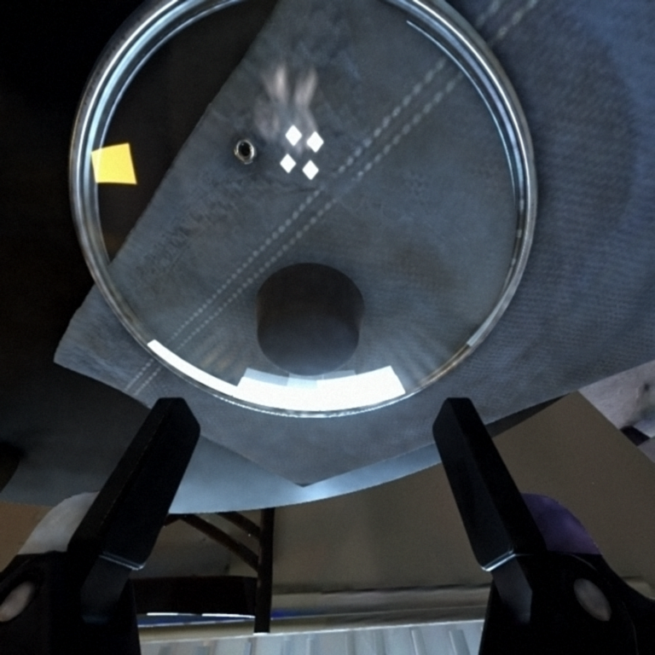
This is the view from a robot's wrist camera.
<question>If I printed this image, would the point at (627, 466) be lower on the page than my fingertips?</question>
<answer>yes</answer>
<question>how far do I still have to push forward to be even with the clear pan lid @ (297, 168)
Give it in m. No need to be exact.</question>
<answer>0.06 meters</answer>
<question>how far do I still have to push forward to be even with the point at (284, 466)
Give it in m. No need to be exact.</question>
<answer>0.08 meters</answer>
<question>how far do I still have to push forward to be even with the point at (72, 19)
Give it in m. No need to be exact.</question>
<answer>0.09 meters</answer>
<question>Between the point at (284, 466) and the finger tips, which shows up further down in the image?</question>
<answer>the point at (284, 466)</answer>
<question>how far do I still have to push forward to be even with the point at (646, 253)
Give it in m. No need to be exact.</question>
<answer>0.08 meters</answer>
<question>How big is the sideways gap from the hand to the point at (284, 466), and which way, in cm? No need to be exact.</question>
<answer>5 centimeters left</answer>
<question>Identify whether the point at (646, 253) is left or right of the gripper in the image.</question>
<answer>right</answer>
